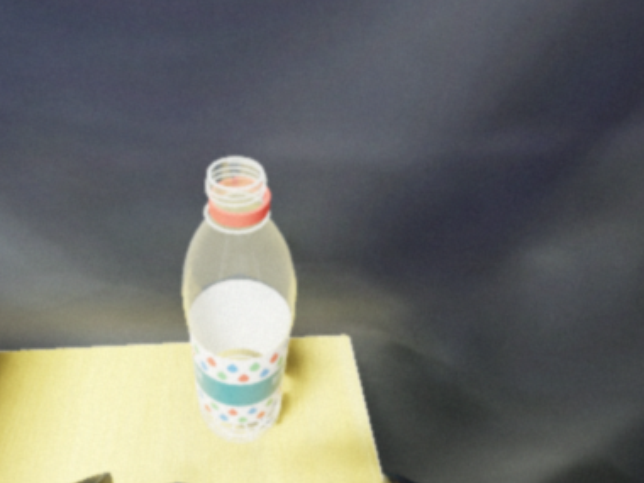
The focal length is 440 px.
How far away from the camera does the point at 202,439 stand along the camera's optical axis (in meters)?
0.322

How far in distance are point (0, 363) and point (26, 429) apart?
73 mm

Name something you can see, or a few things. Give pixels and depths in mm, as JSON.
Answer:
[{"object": "clear plastic bottle", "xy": [231, 331], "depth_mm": 225}]

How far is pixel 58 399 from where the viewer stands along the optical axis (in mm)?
326

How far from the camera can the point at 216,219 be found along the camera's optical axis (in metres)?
0.201

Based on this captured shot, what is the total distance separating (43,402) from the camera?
0.322 metres

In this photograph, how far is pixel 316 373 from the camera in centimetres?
37.9

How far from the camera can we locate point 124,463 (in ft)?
0.984

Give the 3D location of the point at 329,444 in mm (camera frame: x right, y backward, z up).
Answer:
(1, -336, -158)

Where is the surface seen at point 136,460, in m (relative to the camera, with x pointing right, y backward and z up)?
(-0.142, -0.303, -0.164)

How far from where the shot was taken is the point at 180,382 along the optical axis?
35.4 cm

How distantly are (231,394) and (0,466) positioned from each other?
7.57 inches

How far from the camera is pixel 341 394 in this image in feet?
1.209
